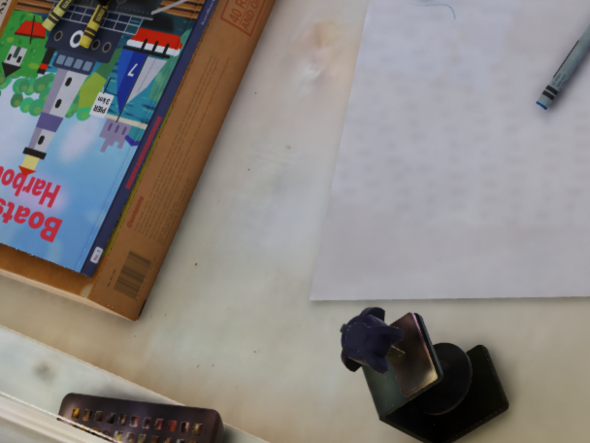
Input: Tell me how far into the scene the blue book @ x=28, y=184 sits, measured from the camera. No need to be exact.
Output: ~128 cm.
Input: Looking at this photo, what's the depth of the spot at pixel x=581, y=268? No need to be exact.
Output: ~104 cm.
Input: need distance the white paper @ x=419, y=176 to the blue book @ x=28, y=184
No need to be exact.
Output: ~31 cm.
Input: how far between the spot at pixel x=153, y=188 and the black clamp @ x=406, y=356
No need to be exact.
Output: ~30 cm.
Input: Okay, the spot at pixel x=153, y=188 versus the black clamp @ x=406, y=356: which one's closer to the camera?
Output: The black clamp @ x=406, y=356.
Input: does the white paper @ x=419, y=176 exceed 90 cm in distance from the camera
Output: Yes.
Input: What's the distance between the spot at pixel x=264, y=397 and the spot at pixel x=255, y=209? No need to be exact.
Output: ~14 cm.
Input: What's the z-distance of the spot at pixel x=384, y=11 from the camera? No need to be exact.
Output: ~122 cm.
